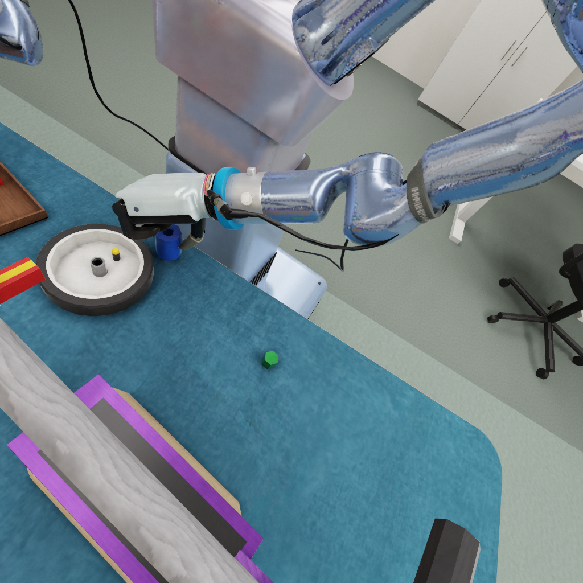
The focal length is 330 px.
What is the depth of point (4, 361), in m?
0.143
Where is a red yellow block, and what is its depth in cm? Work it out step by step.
Position in the image: (23, 280)
Opposite edges: (9, 265), (23, 292)
Span in pixels = sqrt((23 - 9)^2 + (292 - 265)^2) = 30 px
Real span ≈ 2.5 cm
Distance = focal length * real span / span in pixels = 330 * 2.5 / 30 = 27.5 cm
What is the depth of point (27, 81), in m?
1.719
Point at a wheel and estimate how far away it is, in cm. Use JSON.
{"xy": [78, 262], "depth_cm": 46.8}
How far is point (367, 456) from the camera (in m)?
0.461
